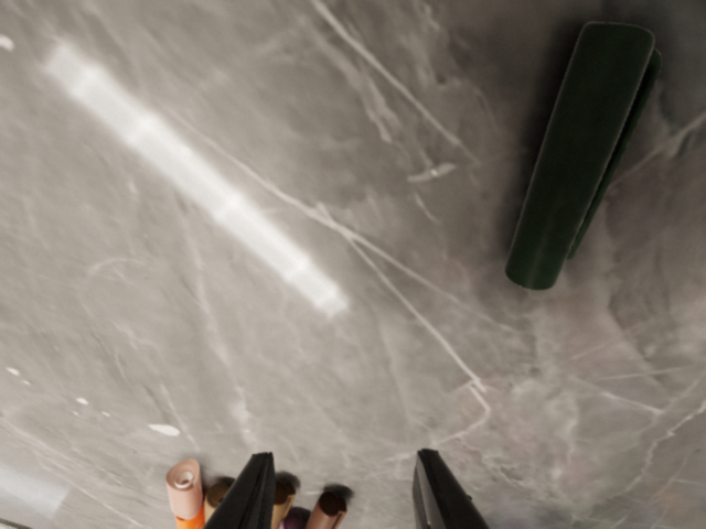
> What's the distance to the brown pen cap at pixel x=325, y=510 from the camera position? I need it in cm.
18.8 centimetres
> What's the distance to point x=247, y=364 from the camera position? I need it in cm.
13.8 centimetres
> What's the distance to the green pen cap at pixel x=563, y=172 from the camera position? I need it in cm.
7.7 centimetres
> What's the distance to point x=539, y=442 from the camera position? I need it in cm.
16.3 centimetres
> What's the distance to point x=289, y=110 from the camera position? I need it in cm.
8.3 centimetres
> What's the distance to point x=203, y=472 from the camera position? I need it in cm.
19.2 centimetres
